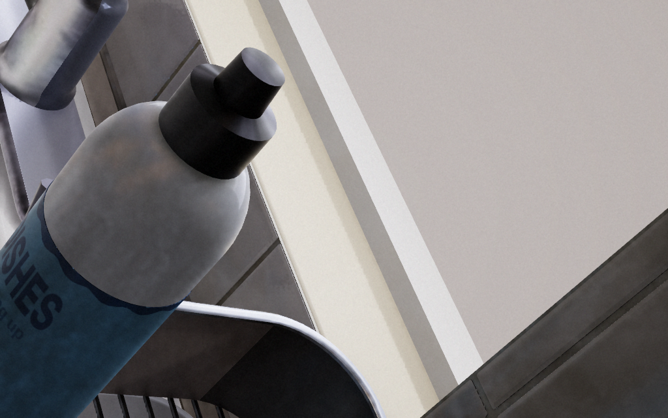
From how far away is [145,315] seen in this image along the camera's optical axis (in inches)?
13.13

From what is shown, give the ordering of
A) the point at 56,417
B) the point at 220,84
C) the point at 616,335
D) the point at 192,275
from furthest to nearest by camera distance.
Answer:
the point at 616,335, the point at 56,417, the point at 192,275, the point at 220,84

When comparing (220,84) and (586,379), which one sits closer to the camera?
(220,84)

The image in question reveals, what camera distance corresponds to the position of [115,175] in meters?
0.31

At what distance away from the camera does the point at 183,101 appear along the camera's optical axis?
308 mm

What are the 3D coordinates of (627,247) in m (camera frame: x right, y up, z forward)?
(0.114, -0.015, 0.453)

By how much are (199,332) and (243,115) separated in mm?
190

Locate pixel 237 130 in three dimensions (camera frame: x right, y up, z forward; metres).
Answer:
(-0.025, 0.020, 0.305)

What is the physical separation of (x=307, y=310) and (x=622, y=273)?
18.3cm

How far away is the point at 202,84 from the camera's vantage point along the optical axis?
30.8 centimetres

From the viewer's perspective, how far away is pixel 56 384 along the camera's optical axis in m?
0.35

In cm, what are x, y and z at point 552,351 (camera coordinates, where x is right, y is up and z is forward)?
(8.8, -5.7, 47.0)

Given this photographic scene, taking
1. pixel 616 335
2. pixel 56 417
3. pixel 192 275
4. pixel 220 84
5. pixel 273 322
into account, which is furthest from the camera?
pixel 273 322

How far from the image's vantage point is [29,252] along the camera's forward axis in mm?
331

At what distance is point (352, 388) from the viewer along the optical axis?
0.51 metres

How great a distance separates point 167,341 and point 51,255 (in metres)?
0.16

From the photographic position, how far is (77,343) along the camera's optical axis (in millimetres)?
336

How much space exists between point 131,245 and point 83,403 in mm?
76

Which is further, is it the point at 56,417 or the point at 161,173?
the point at 56,417

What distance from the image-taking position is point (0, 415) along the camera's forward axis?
355 mm

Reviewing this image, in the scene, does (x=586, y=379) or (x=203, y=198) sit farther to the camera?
(x=586, y=379)

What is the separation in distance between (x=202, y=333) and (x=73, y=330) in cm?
15.1
